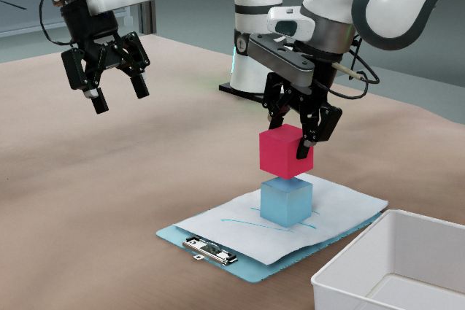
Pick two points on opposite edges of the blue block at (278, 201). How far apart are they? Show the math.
Real size ≈ 8.3 cm
Endpoints: (260, 201), (311, 203)
Apparent size = √((311 - 260)² + (203 - 201)²) = 51 px
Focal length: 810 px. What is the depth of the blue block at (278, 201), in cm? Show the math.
Distance from the camera = focal length × real size / apparent size = 810 × 8.3 / 51 = 131.8 cm
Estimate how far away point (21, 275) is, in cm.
116.0
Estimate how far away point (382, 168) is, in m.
1.545
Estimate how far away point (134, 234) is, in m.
1.281
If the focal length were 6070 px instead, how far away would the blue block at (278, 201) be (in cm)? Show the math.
Distance from the camera = focal length × real size / apparent size = 6070 × 8.3 / 51 = 987.9 cm
